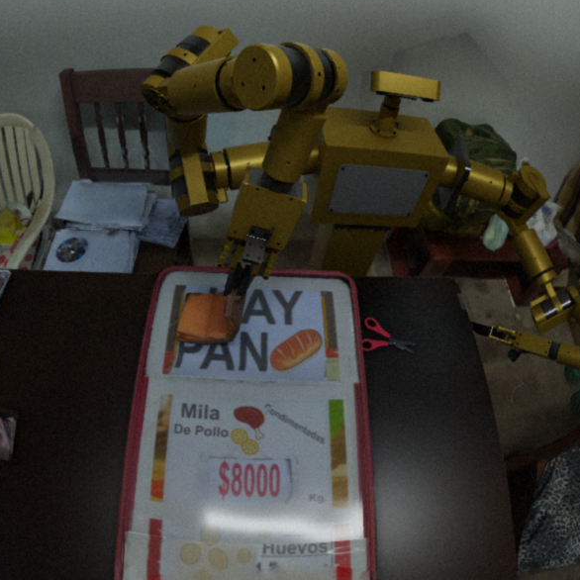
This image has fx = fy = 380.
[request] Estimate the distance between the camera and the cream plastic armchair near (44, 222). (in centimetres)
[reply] 106.6 centimeters
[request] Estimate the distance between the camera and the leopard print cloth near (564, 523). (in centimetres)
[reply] 83.1 centimeters
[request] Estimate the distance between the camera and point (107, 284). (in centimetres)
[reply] 80.4 centimeters
